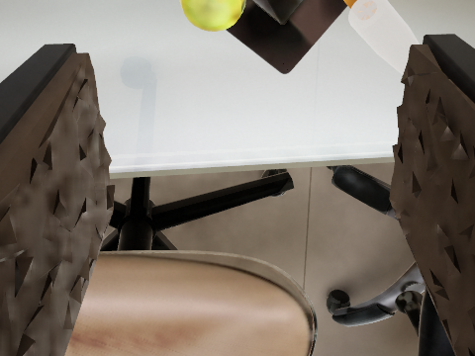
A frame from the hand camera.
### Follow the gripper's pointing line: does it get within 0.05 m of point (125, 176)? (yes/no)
no

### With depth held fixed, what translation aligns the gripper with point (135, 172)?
0.051 m to the left, 0.102 m down

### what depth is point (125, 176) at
approximately 0.278 m

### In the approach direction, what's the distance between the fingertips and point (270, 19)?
approximately 0.073 m

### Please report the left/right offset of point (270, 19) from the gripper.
0.006 m to the right

